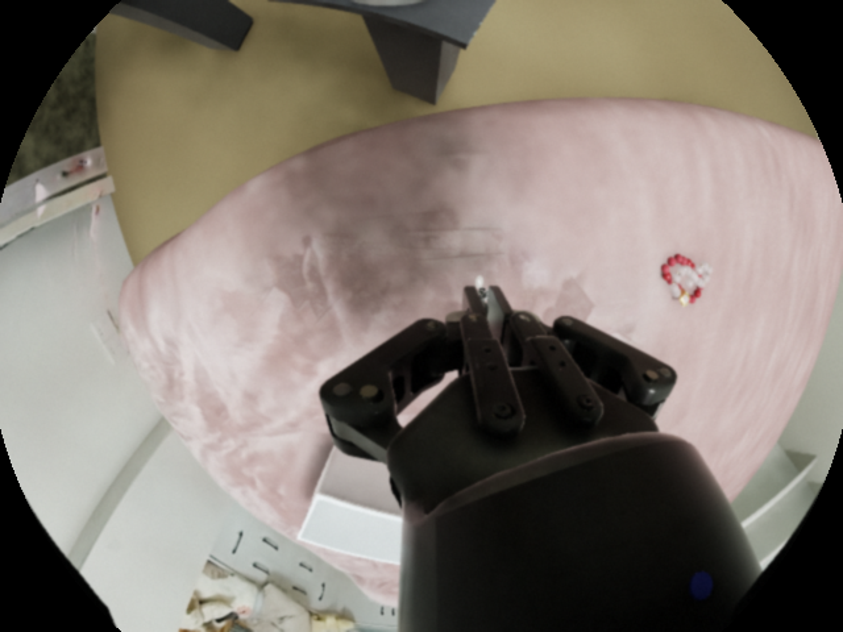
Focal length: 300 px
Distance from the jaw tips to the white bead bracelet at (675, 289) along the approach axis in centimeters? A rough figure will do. 6 centimetres
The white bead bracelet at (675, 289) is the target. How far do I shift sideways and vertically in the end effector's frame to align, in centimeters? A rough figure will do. 22 centimetres right and 1 centimetre down
